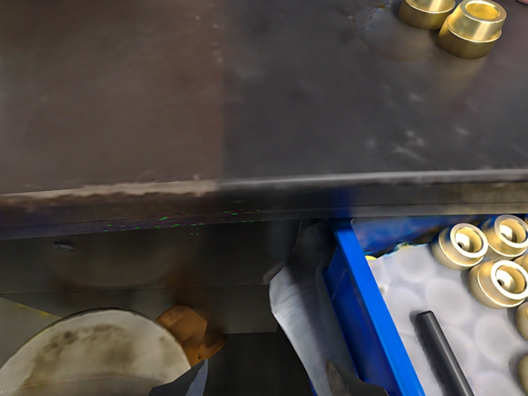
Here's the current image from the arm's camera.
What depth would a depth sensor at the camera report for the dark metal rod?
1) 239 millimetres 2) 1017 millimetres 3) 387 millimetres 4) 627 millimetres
1
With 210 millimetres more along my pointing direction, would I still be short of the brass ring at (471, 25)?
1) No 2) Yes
1
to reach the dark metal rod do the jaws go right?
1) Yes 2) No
1
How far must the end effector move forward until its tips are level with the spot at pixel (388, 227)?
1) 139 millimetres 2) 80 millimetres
1
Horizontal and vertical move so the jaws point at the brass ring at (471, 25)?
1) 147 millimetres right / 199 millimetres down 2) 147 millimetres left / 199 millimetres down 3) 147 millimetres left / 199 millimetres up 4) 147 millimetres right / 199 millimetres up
4
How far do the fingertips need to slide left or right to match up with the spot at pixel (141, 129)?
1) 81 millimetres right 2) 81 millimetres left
2
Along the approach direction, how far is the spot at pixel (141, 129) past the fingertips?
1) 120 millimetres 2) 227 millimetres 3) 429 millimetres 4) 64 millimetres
4
